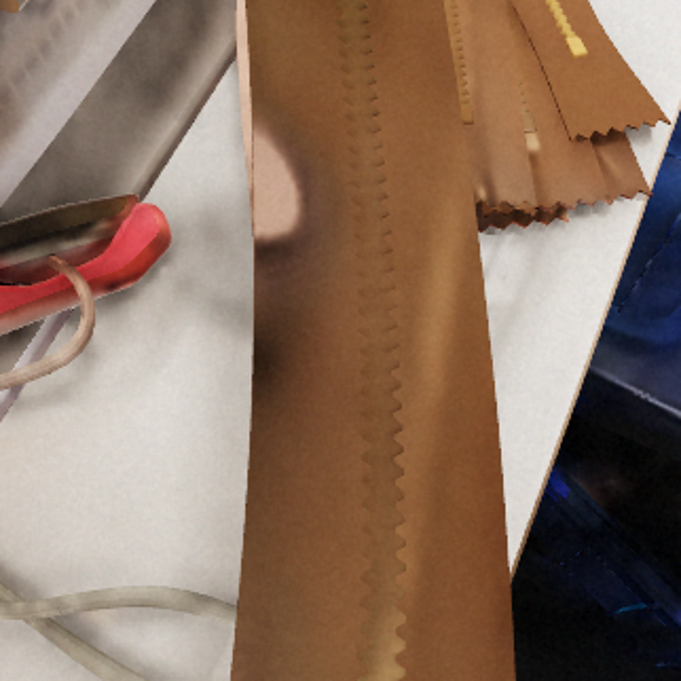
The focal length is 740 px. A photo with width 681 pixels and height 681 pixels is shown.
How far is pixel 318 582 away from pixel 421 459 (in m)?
0.019

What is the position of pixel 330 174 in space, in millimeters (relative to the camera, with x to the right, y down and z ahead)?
(-1, -21, 100)

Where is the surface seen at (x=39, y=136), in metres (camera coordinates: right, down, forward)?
(-0.072, -0.048, 0.185)

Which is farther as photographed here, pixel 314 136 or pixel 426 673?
pixel 314 136

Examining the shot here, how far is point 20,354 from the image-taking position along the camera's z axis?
6.43 inches

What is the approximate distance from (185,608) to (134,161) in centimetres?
10.9

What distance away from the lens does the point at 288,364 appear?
86mm

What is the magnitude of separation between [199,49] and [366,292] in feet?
0.442

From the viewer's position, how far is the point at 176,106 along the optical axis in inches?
7.61

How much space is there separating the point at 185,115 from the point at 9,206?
4.8 cm

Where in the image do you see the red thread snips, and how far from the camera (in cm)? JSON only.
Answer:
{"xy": [130, 250], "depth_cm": 16.6}

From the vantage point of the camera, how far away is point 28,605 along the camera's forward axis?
13.1 cm

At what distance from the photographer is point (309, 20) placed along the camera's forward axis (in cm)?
11.0

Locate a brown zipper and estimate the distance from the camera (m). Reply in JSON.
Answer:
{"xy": [356, 212], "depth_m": 0.098}

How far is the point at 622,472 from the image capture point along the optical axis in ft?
1.960

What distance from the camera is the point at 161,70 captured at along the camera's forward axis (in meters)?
0.199

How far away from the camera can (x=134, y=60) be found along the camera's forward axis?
201 millimetres
